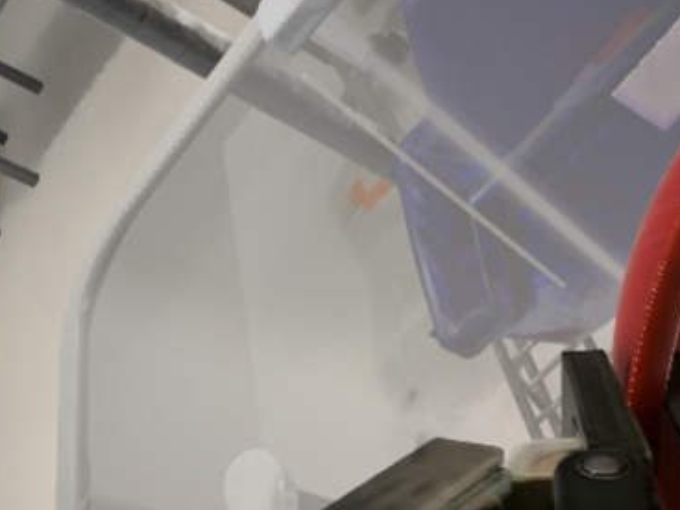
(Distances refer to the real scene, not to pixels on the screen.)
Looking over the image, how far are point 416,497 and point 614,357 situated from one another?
7.0 centimetres

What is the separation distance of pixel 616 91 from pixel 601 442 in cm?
18.5

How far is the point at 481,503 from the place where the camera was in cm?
11.6

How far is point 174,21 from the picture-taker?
0.507 m

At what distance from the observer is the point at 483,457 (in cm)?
11.9

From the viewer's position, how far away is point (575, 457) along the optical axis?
0.413 ft

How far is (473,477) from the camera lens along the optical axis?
0.116 m

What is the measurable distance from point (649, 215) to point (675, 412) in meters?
0.039

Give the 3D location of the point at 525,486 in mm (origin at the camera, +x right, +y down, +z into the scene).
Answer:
(23, 29, 131)

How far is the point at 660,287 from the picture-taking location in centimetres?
14.0

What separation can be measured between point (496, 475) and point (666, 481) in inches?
1.48

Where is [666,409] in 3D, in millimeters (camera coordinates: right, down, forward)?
(45, 21, 143)

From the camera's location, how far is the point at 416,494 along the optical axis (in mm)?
112

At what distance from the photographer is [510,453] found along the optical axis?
0.455 ft

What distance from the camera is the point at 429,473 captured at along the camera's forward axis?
4.57 inches

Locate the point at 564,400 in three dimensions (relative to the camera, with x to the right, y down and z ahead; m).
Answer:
(0.035, 0.023, 0.161)
